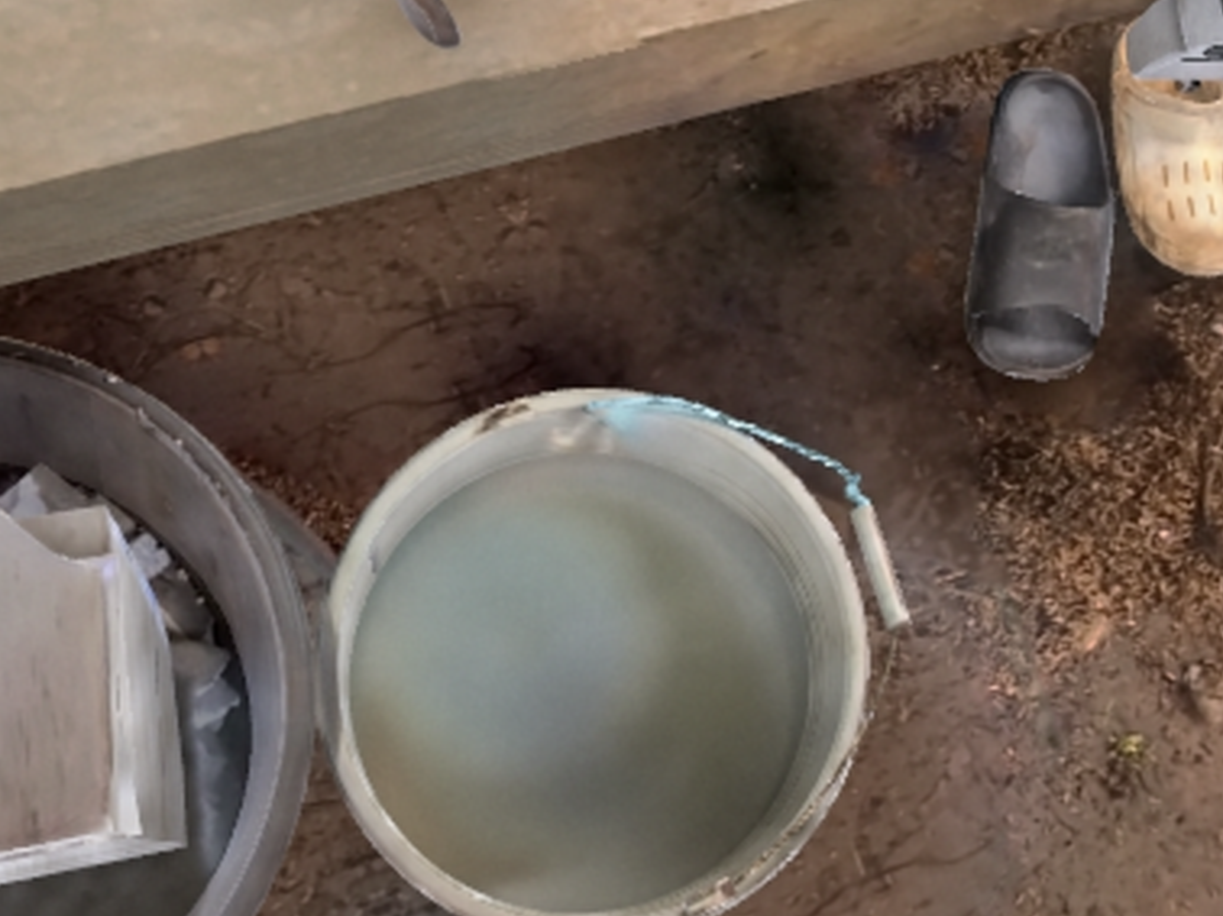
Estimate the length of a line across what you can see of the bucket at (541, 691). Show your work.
True span ≈ 32.0 cm
Opposite edges: (343, 544), (837, 792)
Span in pixels = √((837 - 343)² + (792 - 544)²) = 553 px
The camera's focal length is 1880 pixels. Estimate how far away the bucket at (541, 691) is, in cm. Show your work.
Depth = focal length × true span / span in pixels = 1880 × 32.0 / 553 = 108.8 cm
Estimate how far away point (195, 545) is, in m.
1.11
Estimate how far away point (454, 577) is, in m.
1.17
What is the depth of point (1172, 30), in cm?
141.5
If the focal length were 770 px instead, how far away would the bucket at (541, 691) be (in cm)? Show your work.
Depth = focal length × true span / span in pixels = 770 × 32.0 / 553 = 44.6 cm
